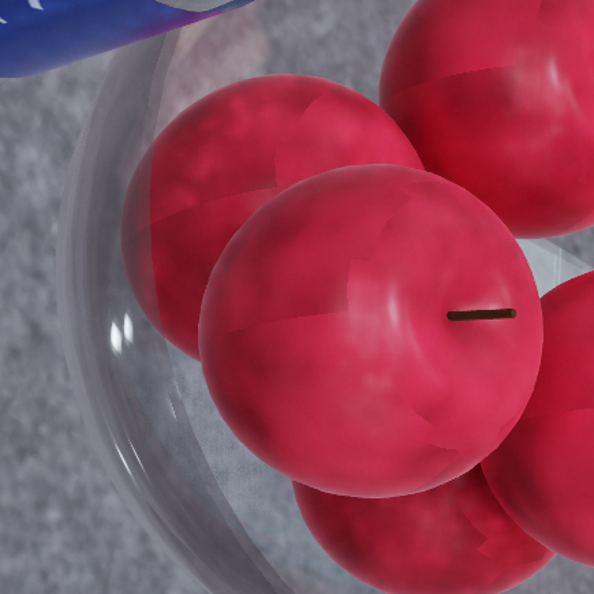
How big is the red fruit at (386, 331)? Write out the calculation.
Real span ≈ 6.9 cm
Opposite edges: (198, 331), (543, 331)
Span in pixels = 543 − 198 = 345 px
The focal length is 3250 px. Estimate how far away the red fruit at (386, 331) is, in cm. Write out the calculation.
Distance = focal length × real span / span in pixels = 3250 × 6.9 / 345 = 65.0 cm
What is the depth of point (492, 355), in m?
0.65
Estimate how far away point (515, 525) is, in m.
0.73
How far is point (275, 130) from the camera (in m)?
0.70
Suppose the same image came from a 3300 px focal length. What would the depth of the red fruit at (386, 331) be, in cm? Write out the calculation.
Distance = focal length × real span / span in pixels = 3300 × 6.9 / 345 = 66.0 cm
